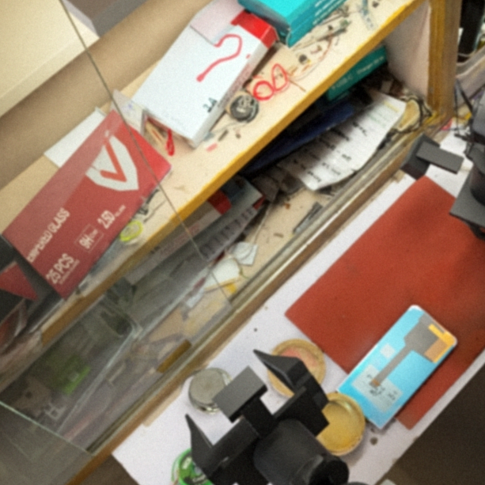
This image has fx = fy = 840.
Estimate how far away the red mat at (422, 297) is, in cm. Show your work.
True size ≈ 19.9 cm
Edges: (358, 238), (482, 352)
Apparent size = √((482 − 358)² + (352 − 238)²) = 168 px
Depth = focal length × true size ÷ apparent size = 840 × 19.9 ÷ 168 = 99.5 cm
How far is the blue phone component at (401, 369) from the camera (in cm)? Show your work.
True size ≈ 6.7 cm
Edges: (375, 345), (420, 386)
Apparent size = √((420 − 375)² + (386 − 345)²) = 61 px
Depth = focal length × true size ÷ apparent size = 840 × 6.7 ÷ 61 = 92.3 cm
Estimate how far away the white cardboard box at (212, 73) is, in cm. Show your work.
True size ≈ 8.5 cm
Edges: (172, 44), (236, 91)
Apparent size = √((236 − 172)² + (91 − 44)²) = 79 px
Depth = focal length × true size ÷ apparent size = 840 × 8.5 ÷ 79 = 90.4 cm
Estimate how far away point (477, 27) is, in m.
1.054
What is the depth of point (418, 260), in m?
1.006
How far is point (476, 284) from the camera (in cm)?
98.6
